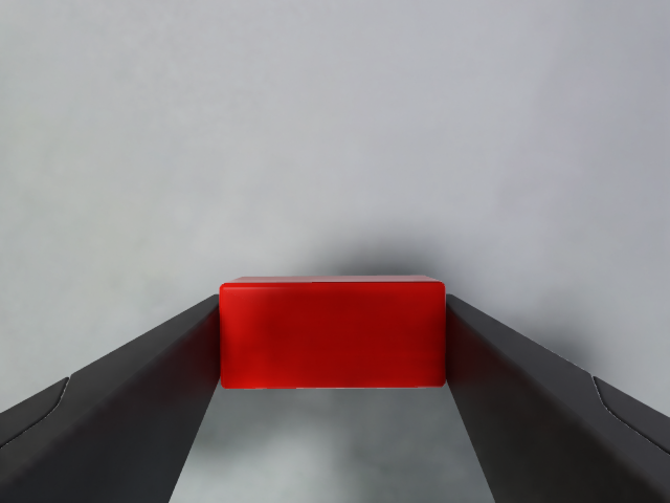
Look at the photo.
the red block near (x=353, y=327) distance from viewpoint: 7 centimeters
deeper of point (x=30, y=429) and point (x=166, y=110): point (x=166, y=110)
farther item, point (x=63, y=345) vs point (x=321, y=365): point (x=63, y=345)
spatial distance point (x=63, y=345) to the red block near (x=353, y=327): 14 centimeters
true distance point (x=30, y=429) to point (x=119, y=50): 15 centimeters
distance camera to point (x=423, y=444): 12 centimeters
